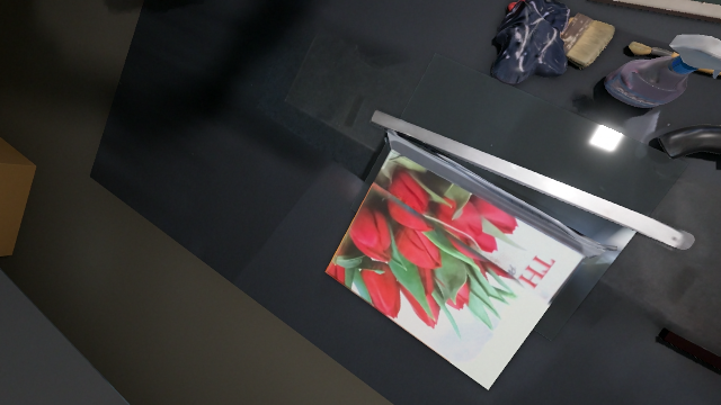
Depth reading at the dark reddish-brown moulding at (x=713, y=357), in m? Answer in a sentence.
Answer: The dark reddish-brown moulding at (x=713, y=357) appears at a camera distance of 0.528 m.
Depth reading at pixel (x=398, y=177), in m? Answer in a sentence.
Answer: Pixel (x=398, y=177) appears at a camera distance of 0.715 m.
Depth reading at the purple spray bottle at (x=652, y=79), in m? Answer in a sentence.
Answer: The purple spray bottle at (x=652, y=79) appears at a camera distance of 0.480 m.
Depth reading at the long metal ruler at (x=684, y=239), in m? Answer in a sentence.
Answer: The long metal ruler at (x=684, y=239) appears at a camera distance of 0.550 m.
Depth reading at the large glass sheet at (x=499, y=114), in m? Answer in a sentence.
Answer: The large glass sheet at (x=499, y=114) appears at a camera distance of 0.650 m.
